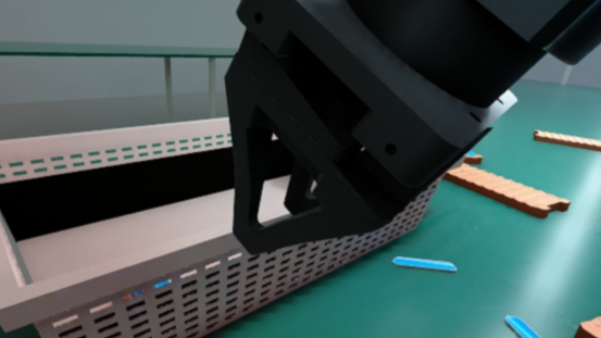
the perforated basket near (x=173, y=217) distance to camera: 41.8 cm
the tan grooved board near (x=561, y=138) depth (from camera): 94.7 cm
true distance the perforated basket near (x=173, y=217) to the tan grooved board near (x=561, y=138): 94.6 cm
the surface at (x=455, y=277) to the surface at (x=471, y=289) straight line: 1.9 cm
the surface at (x=510, y=152)-the surface at (x=226, y=259) closer to camera: The surface at (x=226, y=259)
